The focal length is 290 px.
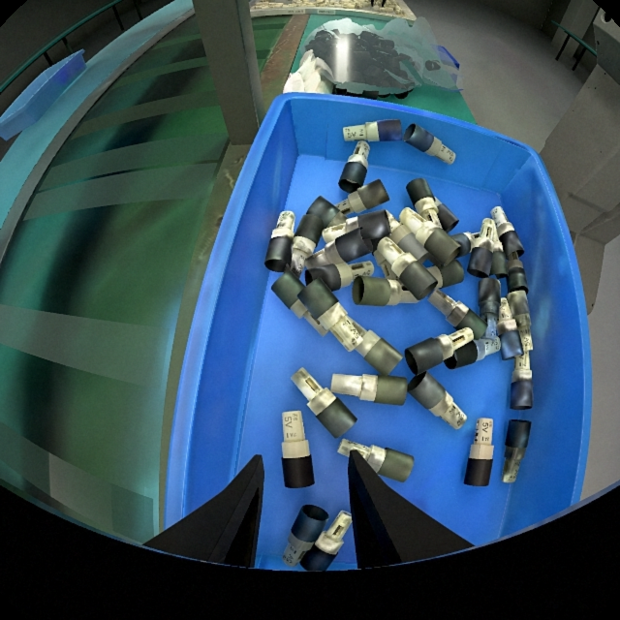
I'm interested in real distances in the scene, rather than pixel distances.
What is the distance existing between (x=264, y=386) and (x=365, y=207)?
17.6 centimetres

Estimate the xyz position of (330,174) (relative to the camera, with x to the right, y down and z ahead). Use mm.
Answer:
(22, -143, 284)

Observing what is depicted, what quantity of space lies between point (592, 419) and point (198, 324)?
1.627 meters

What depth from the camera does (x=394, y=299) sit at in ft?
0.698

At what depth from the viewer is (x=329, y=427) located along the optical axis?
193 millimetres

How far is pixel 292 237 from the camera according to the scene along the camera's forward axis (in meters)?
0.241

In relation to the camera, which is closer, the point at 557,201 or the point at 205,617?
the point at 205,617

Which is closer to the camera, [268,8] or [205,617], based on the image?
[205,617]

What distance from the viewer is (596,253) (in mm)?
573

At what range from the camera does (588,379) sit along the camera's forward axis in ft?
0.470

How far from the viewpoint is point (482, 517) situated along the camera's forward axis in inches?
7.03

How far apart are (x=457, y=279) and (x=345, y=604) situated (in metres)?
0.256

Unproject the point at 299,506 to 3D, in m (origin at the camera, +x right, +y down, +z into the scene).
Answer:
(-0.008, 0.153, 0.190)

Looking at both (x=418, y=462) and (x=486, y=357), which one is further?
(x=486, y=357)

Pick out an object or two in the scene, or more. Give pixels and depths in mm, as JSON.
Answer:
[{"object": "cream plastic component", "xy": [482, 430], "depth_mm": 192}, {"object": "assembly", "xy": [519, 429], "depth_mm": 183}]

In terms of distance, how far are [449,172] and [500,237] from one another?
0.093 m

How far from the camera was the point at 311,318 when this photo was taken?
8.67 inches

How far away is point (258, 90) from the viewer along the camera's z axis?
0.826 ft
